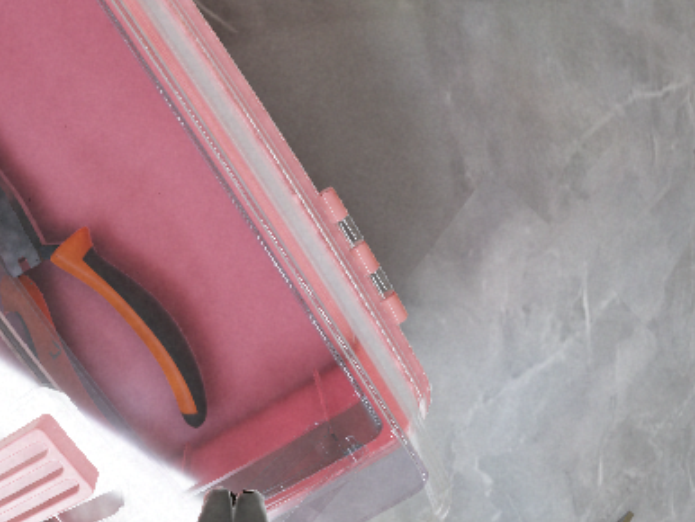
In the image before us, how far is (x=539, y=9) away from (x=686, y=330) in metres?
0.183

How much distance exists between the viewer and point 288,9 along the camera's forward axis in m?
0.214

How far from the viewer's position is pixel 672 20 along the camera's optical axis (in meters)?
0.243

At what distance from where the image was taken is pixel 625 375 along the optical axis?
28.1 centimetres

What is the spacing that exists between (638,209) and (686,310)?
2.68 inches

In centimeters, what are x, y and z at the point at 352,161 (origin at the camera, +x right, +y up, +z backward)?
(0.2, 4.0, -23.2)

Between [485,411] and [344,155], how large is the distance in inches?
5.40

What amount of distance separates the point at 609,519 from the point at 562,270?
0.166m

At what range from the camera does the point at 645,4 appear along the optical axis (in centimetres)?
23.9

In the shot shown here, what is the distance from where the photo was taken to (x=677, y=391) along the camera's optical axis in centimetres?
29.2

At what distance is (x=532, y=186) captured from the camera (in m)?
0.248

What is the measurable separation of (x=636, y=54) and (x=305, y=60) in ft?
0.515

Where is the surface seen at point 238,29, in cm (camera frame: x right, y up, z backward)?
(-4.0, 9.1, -21.3)

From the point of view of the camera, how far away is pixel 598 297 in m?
0.267

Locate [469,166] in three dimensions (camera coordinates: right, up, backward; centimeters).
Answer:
(5.2, 4.0, -24.1)

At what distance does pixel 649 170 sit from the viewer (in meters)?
0.257

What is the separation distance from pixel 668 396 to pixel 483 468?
4.62 inches

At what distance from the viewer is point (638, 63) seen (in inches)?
9.64
